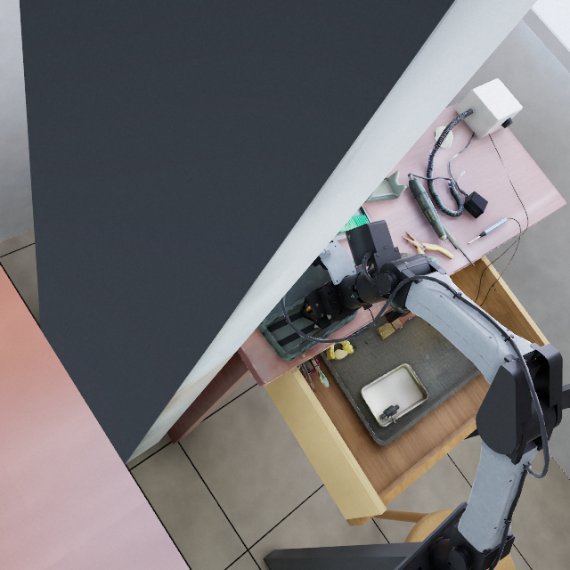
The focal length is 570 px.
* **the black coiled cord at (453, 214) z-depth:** 1.3 m
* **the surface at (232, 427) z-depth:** 1.9 m
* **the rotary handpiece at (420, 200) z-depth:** 1.3 m
